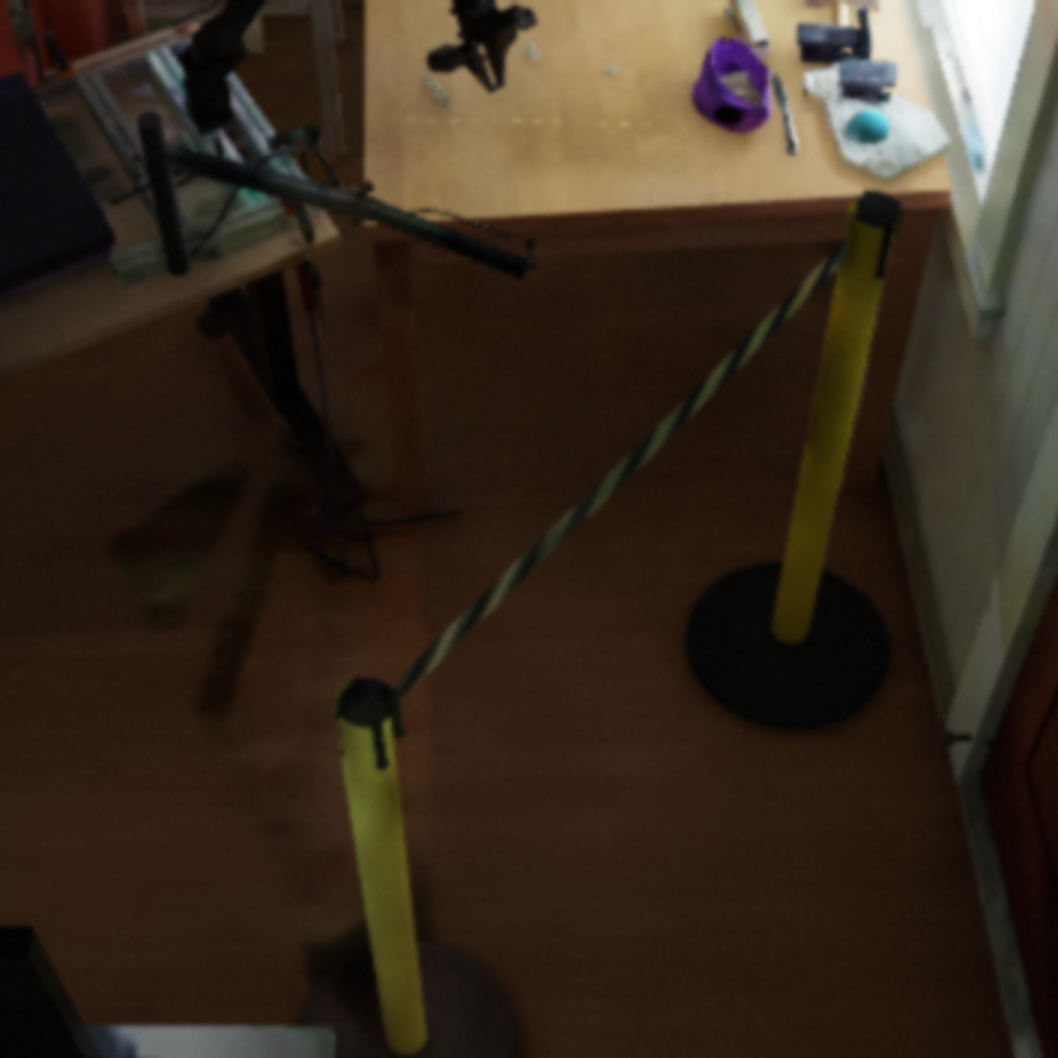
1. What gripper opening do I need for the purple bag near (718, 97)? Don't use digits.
Twelve centimetres.
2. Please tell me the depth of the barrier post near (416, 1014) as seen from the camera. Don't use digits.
Two hundred seventy centimetres.
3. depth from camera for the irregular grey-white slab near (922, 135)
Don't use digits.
Two hundred eighty-six centimetres.
